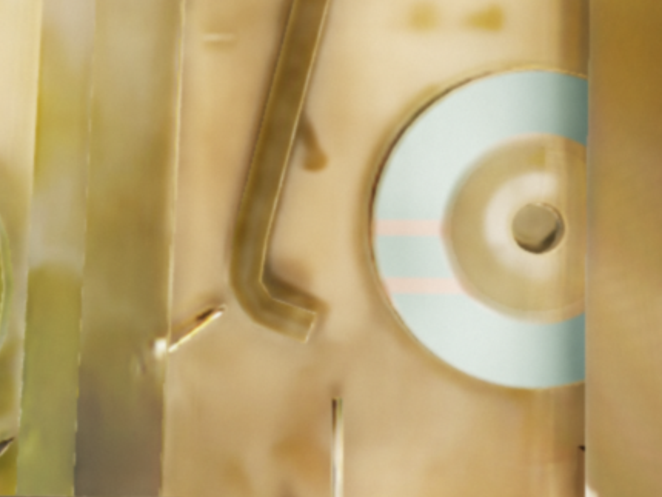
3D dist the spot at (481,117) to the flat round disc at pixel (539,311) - 6.3 centimetres
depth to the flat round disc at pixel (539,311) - 19.3 centimetres
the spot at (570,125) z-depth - 19.5 centimetres
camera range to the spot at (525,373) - 19.3 centimetres
